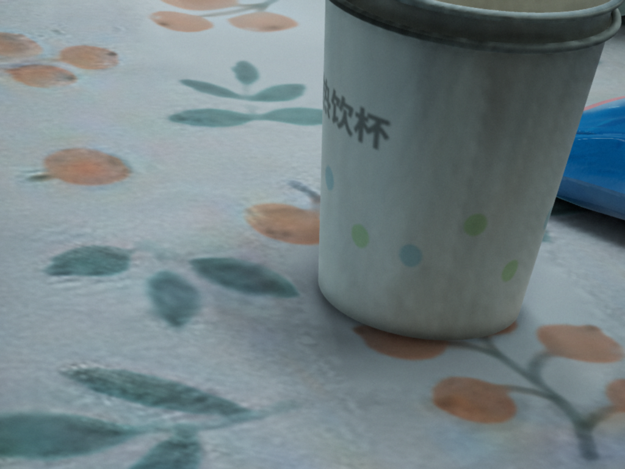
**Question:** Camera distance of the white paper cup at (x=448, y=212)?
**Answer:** It's roughly 42.8 centimetres from the lens.

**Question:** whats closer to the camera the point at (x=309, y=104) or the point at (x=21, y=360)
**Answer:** Closer: the point at (x=21, y=360)

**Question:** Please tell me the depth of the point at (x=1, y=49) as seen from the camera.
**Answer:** About 58.7 centimetres from the camera.

